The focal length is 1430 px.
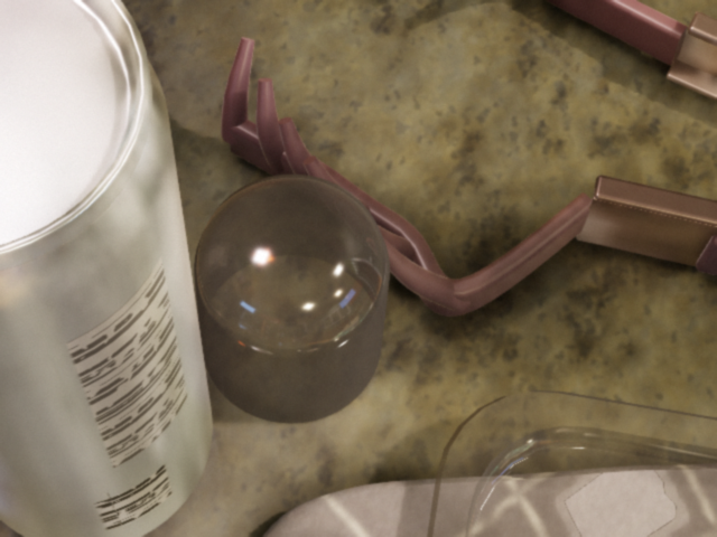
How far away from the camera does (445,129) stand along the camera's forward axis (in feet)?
1.225

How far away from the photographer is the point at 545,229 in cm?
34.3

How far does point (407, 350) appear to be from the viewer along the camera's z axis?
1.138ft

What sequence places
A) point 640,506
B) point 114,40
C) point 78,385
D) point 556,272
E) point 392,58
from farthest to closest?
1. point 392,58
2. point 556,272
3. point 640,506
4. point 78,385
5. point 114,40

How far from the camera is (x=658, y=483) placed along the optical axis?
1.064 feet

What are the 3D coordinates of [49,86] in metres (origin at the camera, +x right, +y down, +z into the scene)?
(-0.043, -0.025, 0.199)

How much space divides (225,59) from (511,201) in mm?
85

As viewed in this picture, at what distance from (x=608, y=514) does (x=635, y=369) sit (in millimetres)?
42

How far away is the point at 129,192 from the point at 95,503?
0.106 m

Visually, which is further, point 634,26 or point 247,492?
point 634,26

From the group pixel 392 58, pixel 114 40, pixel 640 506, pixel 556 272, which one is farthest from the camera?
pixel 392 58

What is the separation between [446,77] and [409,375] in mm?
85

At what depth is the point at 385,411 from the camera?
34.0 cm

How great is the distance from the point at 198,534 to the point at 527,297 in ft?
0.325

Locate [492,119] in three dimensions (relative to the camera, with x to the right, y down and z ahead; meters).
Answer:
(0.035, -0.039, 0.375)

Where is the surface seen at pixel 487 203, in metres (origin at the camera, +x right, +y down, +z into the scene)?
(0.033, -0.017, 0.365)

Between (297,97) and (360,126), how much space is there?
0.061ft

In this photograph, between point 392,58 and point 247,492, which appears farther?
point 392,58

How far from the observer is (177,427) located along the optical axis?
280 millimetres

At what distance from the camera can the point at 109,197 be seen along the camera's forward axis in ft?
0.622

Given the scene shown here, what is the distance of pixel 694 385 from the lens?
0.347 meters

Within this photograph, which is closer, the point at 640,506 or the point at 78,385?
the point at 78,385

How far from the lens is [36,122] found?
19.6cm
